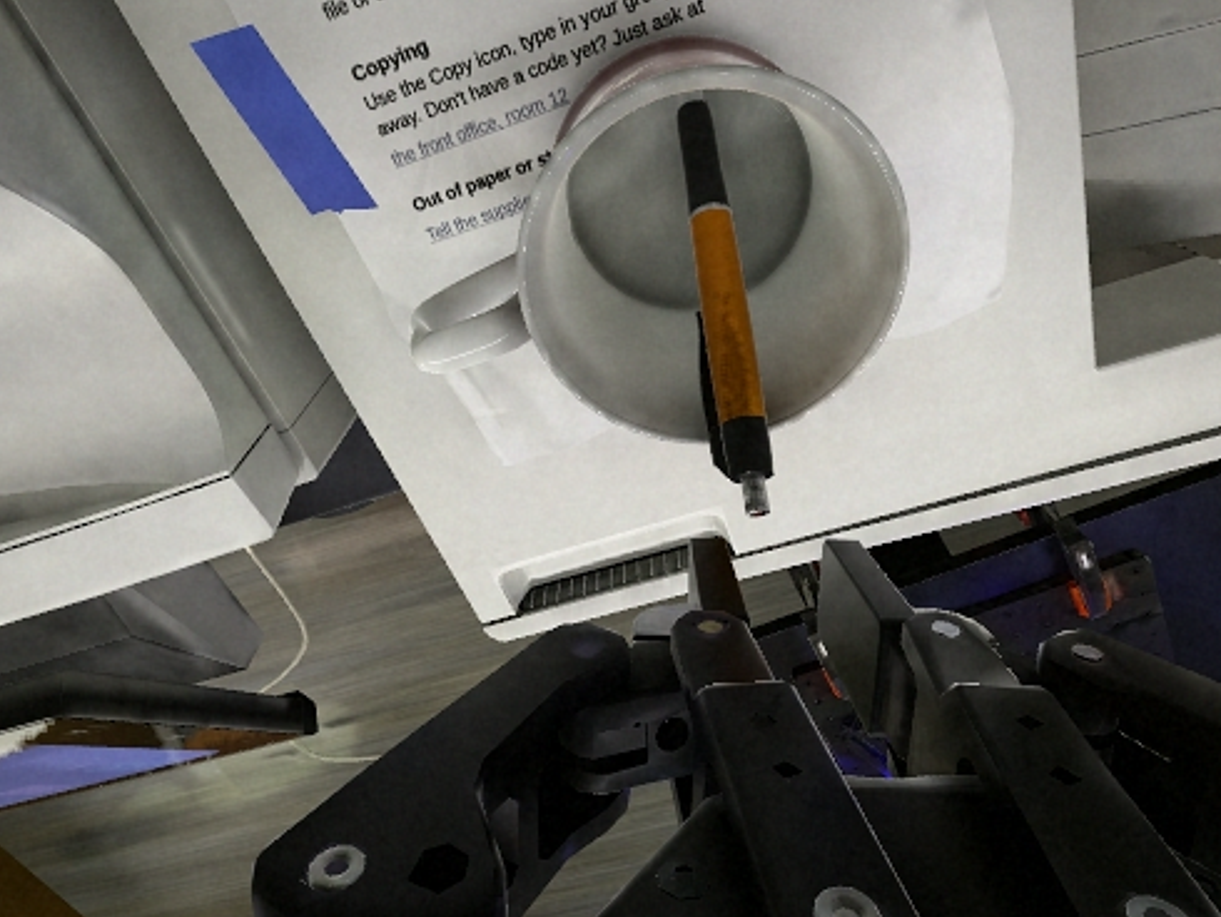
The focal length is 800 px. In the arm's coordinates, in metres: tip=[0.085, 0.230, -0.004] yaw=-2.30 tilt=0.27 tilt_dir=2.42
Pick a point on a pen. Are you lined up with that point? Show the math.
Pen: at (728, 387)
Where the gripper would land: (751, 503)
Offset right in the image: about -0.005 m
Offset up in the image: about 0.021 m
Image right, in the arm's axes = (cos(yaw), sin(yaw)) = (cos(-2.30), sin(-2.30)) = (-0.666, -0.746)
Image up, in the arm's axes = (-sin(yaw), cos(yaw)) = (0.746, -0.666)
Move = offset right * image right + offset up * image up = -0.005 * (-0.666, -0.746) + 0.021 * (0.746, -0.666) = (0.019, -0.010) m
Target = tip + move = (0.085, 0.230) + (0.019, -0.010) = (0.104, 0.220) m
Distance to move = sqrt(0.019^2 + (-0.010)^2) = 0.021 m
Lined up (within 0.02 m)? 0.021 >= 0.02, so no
